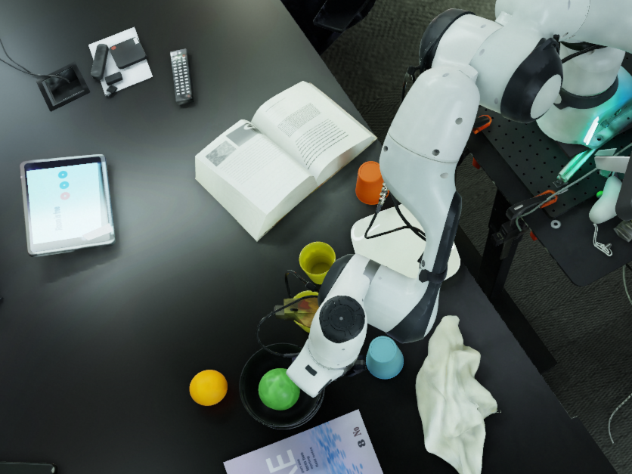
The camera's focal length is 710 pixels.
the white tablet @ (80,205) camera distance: 5.5 ft
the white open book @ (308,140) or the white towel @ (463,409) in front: the white towel
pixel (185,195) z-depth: 5.6 ft
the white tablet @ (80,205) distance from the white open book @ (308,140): 1.9 ft
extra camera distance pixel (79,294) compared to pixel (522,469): 0.9 ft
